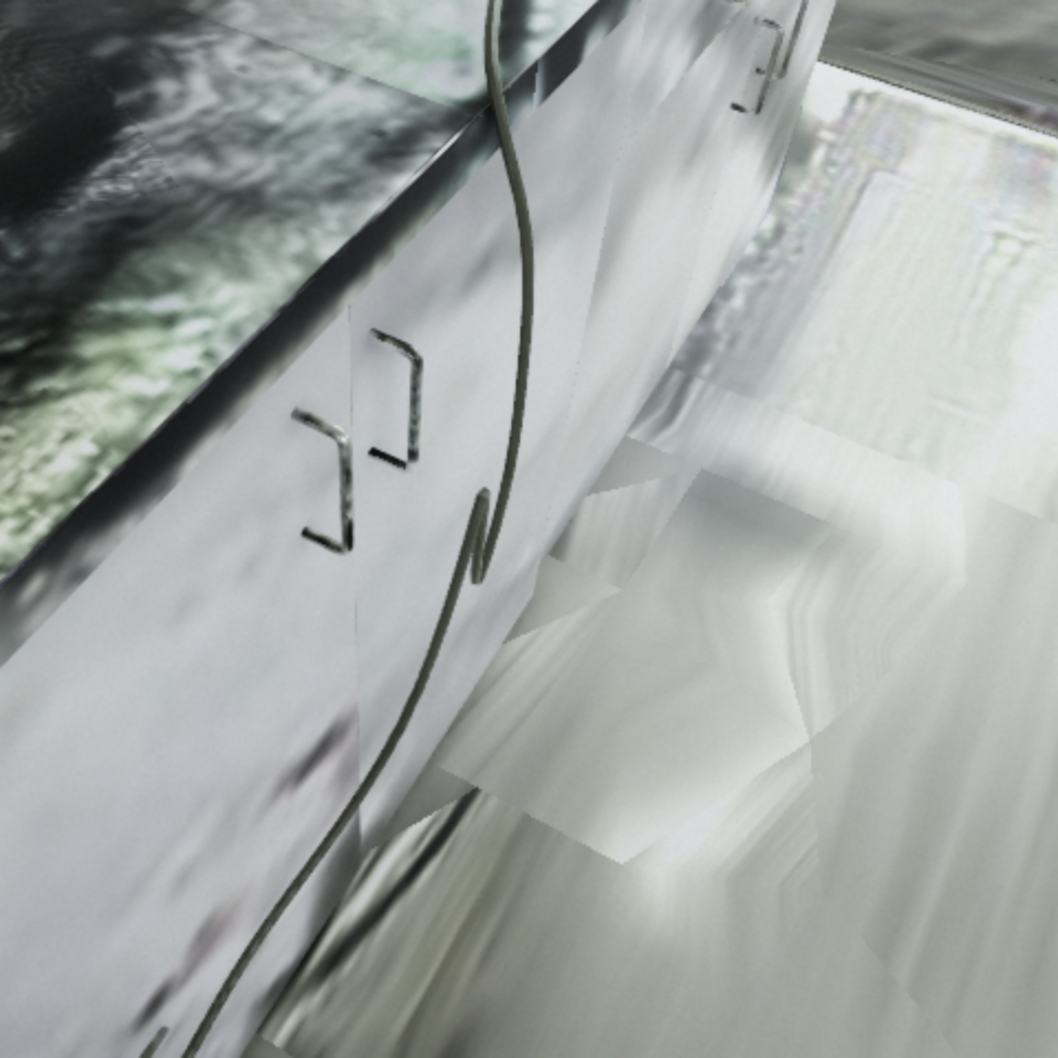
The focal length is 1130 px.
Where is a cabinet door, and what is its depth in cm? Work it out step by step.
Location: (638, 274)
Edges: (546, 521), (734, 13)
Apparent size = sqrt((734 - 546)^2 + (521 - 13)^2) = 542 px
Real size: about 56.7 cm
Depth = focal length * real size / apparent size = 1130 * 56.7 / 542 = 118.2 cm
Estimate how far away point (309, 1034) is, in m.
1.122
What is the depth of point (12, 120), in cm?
58.1
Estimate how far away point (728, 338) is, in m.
1.802
